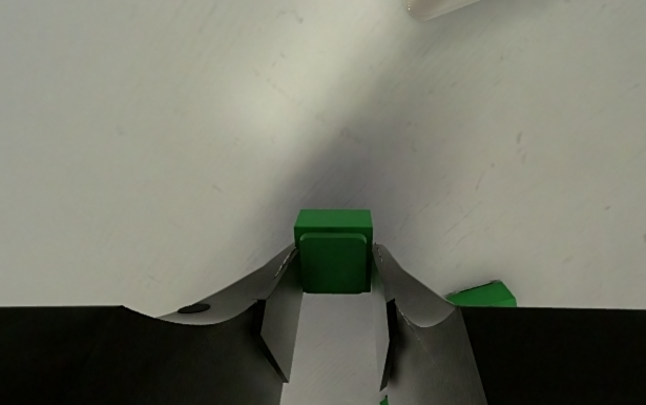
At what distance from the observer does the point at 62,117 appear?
194 millimetres

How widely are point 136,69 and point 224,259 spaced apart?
0.374ft

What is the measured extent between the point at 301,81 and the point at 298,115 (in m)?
0.017

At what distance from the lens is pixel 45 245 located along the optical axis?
8.71 inches

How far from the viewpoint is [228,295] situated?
85mm

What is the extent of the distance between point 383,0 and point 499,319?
0.170 meters

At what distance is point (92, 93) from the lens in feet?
0.617

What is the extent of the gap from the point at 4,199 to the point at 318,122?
0.193 m

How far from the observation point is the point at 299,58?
0.568 feet

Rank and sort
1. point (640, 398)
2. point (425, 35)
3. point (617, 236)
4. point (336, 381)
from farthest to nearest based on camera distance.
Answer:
point (336, 381), point (617, 236), point (425, 35), point (640, 398)

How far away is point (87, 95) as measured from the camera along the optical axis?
0.619ft

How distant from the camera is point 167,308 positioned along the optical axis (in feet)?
0.758

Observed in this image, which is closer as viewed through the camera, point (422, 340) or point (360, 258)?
point (422, 340)

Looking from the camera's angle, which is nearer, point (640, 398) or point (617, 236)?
point (640, 398)

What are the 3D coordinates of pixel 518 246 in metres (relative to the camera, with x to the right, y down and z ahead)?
(0.129, 0.030, 0.195)

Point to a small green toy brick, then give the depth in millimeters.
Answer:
(341,244), 125 millimeters

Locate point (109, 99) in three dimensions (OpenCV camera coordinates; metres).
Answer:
(-0.109, -0.053, 0.188)

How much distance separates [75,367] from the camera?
0.030 m
